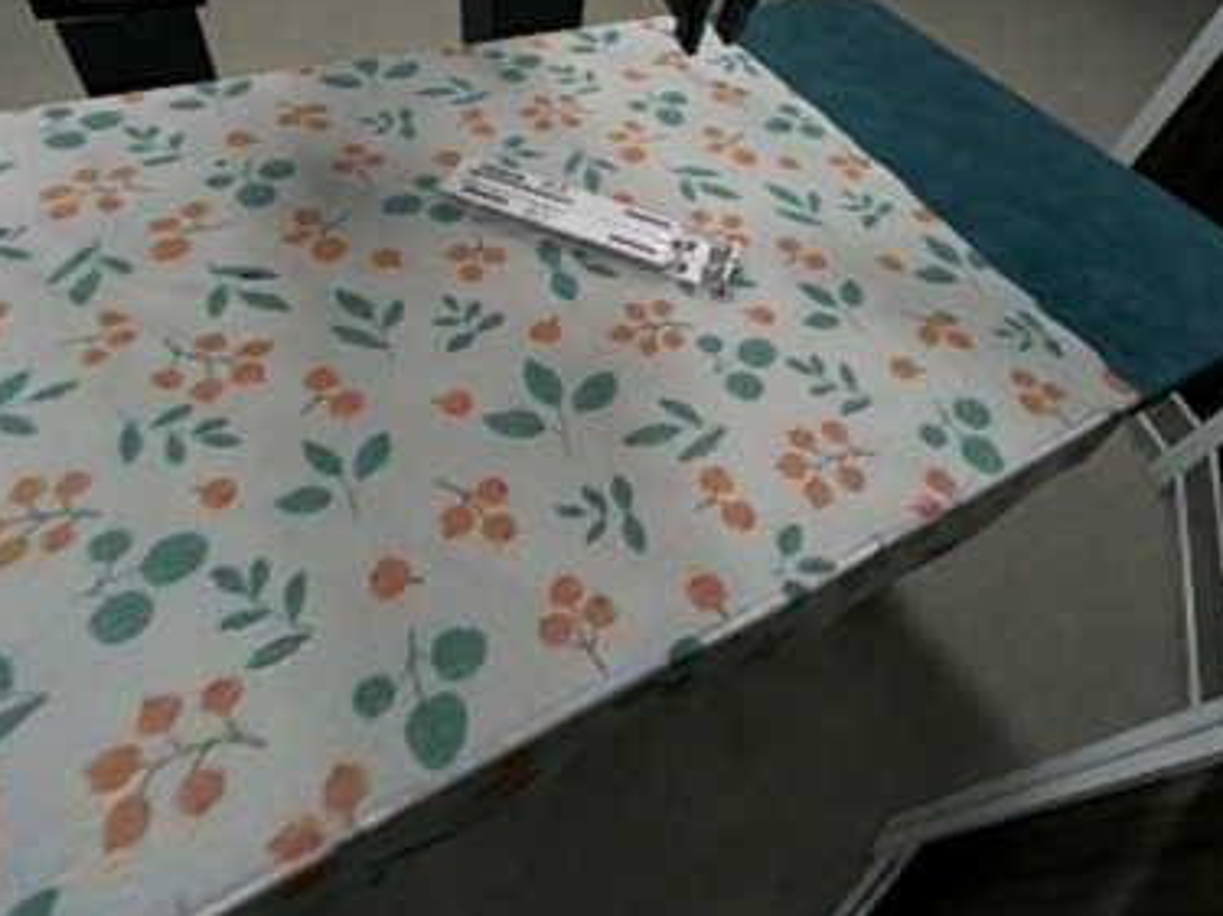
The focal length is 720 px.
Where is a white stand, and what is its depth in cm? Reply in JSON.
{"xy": [477, 184], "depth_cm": 67.3}
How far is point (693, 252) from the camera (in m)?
0.673
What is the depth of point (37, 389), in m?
0.497
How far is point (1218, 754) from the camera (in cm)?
52.8
